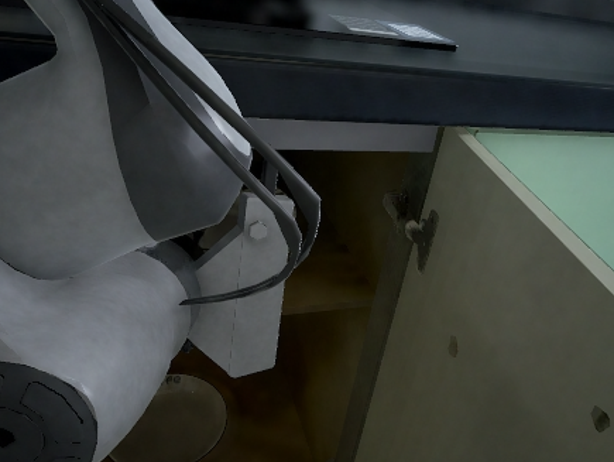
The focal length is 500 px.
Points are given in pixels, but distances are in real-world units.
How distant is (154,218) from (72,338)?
0.06m

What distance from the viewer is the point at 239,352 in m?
0.39

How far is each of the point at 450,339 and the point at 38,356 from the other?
0.916 feet

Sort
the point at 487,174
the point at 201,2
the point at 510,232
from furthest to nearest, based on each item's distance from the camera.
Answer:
1. the point at 201,2
2. the point at 487,174
3. the point at 510,232

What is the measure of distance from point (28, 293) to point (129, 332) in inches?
1.81

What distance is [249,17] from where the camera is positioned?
385mm

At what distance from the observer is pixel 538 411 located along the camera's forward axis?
0.27m

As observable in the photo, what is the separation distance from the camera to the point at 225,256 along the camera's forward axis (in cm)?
36.5

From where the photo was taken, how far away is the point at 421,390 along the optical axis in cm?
43.4

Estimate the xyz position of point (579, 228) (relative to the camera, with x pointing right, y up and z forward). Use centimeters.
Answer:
(28.2, 0.3, 50.1)

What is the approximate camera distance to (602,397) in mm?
222

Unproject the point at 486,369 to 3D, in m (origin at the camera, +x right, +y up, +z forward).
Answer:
(0.120, -0.092, 0.326)

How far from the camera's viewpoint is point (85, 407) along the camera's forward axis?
0.21m

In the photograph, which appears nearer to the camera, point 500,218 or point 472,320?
point 500,218

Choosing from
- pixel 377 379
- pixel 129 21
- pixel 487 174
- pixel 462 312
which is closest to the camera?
pixel 129 21

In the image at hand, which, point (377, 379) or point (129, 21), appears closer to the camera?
point (129, 21)

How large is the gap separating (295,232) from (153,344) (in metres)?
0.10

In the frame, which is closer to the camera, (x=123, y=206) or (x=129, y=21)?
(x=129, y=21)

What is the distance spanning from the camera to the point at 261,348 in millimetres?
390

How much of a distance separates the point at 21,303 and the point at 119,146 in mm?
80

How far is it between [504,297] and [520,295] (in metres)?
0.02

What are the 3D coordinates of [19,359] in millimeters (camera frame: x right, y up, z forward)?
(-109, -49, 201)

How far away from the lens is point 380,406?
54.6 cm
